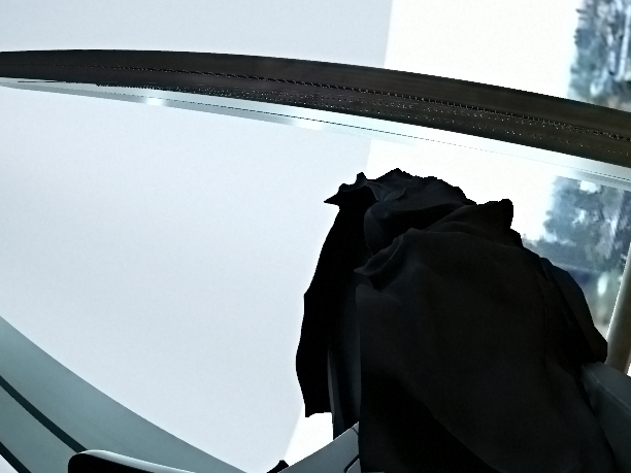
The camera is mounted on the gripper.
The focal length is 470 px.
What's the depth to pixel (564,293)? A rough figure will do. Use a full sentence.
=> Along the camera's viewing axis, pixel (564,293) is 9 cm out.
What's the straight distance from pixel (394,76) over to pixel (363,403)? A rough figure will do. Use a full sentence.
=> The 3D distance between pixel (394,76) and pixel (363,403) comes to 50 cm.
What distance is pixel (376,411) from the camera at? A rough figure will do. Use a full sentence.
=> The range from the camera to pixel (376,411) is 7 cm.
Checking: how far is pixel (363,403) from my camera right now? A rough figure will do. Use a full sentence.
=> The camera depth at pixel (363,403) is 6 cm.
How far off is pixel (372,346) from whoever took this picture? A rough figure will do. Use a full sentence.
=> Pixel (372,346) is at a depth of 7 cm.
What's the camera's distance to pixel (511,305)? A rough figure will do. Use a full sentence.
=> The camera sees pixel (511,305) at a depth of 8 cm.
